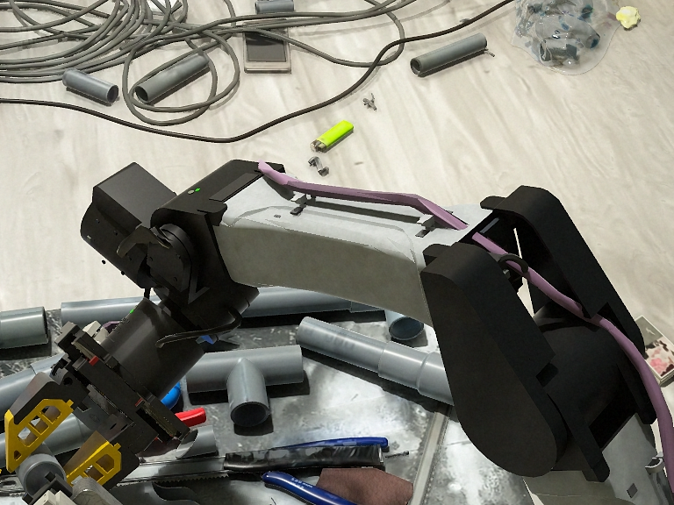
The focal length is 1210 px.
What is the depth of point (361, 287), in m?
0.684
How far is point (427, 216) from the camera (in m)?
0.643
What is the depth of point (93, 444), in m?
0.820
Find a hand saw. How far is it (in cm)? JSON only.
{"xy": [338, 457], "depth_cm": 100.3}
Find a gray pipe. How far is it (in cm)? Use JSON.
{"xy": [325, 341], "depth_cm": 108.1}
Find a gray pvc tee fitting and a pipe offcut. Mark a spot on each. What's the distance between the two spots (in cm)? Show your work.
Gray pvc tee fitting: pixel (247, 401), depth ≈ 101.6 cm
Pipe offcut: pixel (426, 61), depth ≈ 190.0 cm
Difference across the image ≈ 47.6 cm
Depth difference = 190.0 - 101.6 = 88.4 cm
Distance = √(difference across the image² + depth difference²) = √(47.6² + 88.4²) = 100.4 cm
